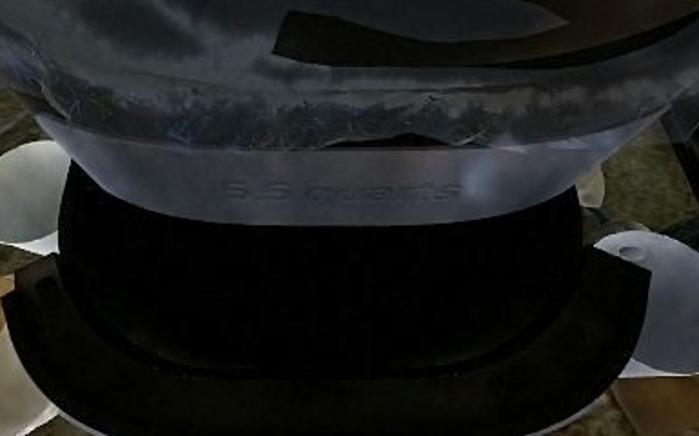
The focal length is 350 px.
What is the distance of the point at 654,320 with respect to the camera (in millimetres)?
279

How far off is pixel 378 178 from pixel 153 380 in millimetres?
109

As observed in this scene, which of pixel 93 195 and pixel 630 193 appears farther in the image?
pixel 630 193

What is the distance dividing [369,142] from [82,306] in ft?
0.435

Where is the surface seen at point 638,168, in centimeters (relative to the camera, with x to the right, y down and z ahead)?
(30.3, -4.6, 43.9)

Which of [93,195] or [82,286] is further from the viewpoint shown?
[93,195]

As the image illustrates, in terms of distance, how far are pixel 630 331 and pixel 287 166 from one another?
0.469 ft

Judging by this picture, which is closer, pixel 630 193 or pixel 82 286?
pixel 82 286

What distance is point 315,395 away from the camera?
4.74 inches

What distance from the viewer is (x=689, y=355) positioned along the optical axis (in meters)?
0.240

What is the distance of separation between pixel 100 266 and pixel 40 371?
59 mm

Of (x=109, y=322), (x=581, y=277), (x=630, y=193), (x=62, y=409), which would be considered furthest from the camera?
(x=630, y=193)

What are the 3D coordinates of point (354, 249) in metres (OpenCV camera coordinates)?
(0.000, 0.029, 0.286)

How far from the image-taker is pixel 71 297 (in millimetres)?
126

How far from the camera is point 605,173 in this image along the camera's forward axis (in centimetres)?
43.2

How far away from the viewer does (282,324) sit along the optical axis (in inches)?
9.88

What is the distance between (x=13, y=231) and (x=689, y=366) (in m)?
0.477

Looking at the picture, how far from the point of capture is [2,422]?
215 mm

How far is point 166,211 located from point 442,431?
134mm

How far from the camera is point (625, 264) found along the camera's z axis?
16.0 cm

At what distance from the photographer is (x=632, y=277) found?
0.512 feet

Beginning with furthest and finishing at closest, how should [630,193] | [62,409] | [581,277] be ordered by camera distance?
[630,193] > [581,277] > [62,409]

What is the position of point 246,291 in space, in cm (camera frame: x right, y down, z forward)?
(-8.5, 6.0, 25.9)
